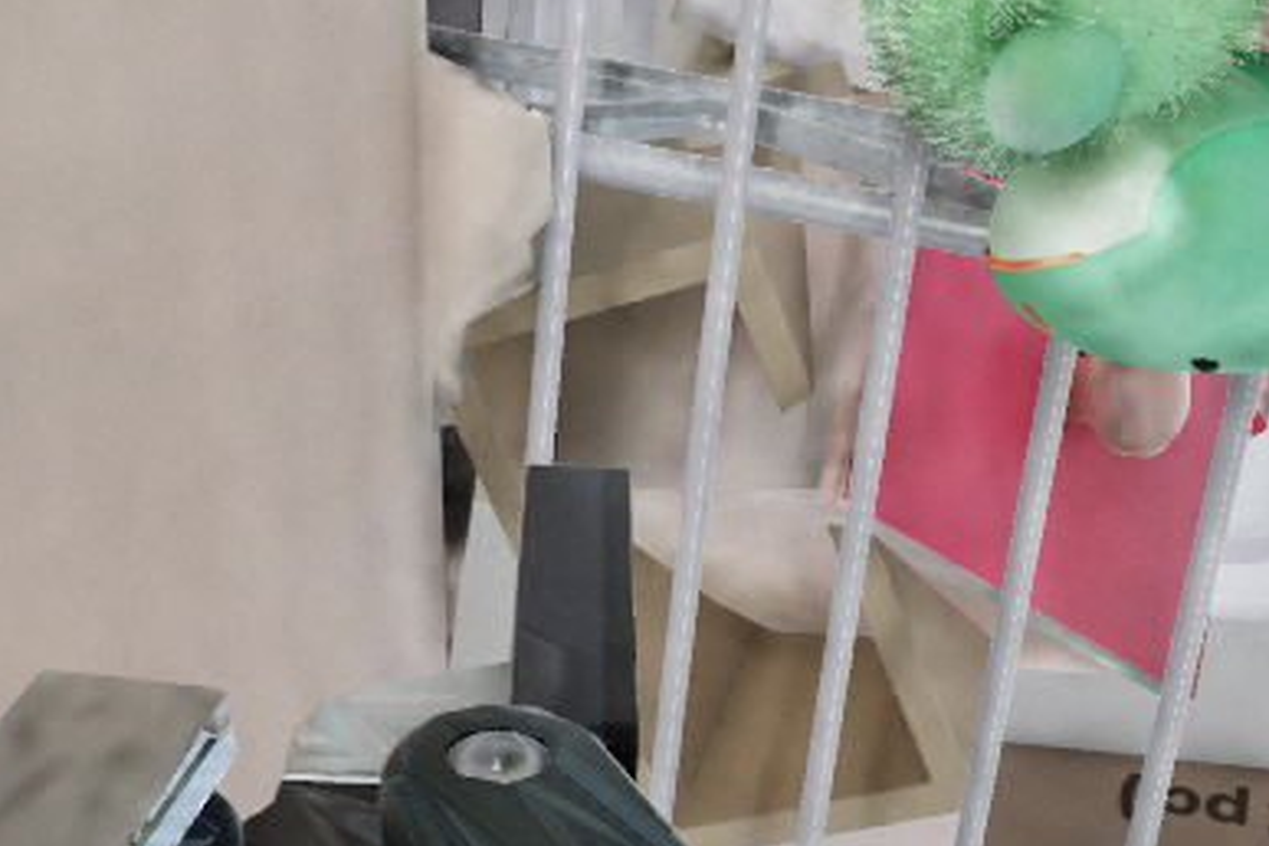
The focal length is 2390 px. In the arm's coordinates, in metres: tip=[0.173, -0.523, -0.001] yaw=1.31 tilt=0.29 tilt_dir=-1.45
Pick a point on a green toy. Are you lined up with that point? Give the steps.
Green toy: pixel (1067, 40)
Going straight down, the gripper lands at: (1107, 238)
Gap right in the image ≈ -0.005 m
Gap up in the image ≈ 0.020 m
Image right, in the arm's axes = (cos(yaw), sin(yaw)) = (cos(1.31), sin(1.31)) = (0.258, 0.966)
Image up, in the arm's axes = (-sin(yaw), cos(yaw)) = (-0.966, 0.258)
Move = gap right * image right + gap up * image up = -0.005 * (0.258, 0.966) + 0.020 * (-0.966, 0.258) = (-0.021, 0.000) m
Target = tip + move = (0.173, -0.523) + (-0.021, 0.000) = (0.152, -0.523) m
Distance to move = sqrt((-0.021)^2 + 0.000^2) = 0.021 m
Lined up (within 0.02 m)? 0.021 >= 0.02, so no
